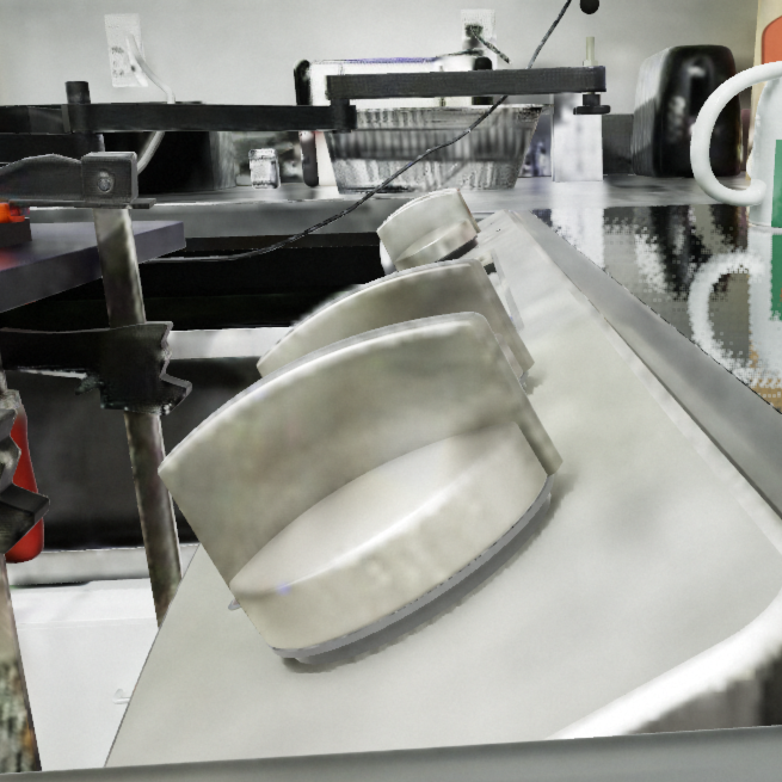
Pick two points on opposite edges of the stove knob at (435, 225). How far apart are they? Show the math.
Actual size ≈ 5.3 cm
Edge pixels: (387, 252), (469, 208)
Size in the image = √((469 - 387)² + (252 - 208)²) = 93 px
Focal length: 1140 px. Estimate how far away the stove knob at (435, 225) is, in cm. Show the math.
Depth = focal length × actual size / size in the image = 1140 × 5.3 / 93 = 65.0 cm
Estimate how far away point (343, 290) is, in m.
1.792
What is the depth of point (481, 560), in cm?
15.5
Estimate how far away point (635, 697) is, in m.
0.108
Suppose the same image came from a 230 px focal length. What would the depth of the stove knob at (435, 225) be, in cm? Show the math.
Depth = focal length × actual size / size in the image = 230 × 5.3 / 93 = 13.1 cm
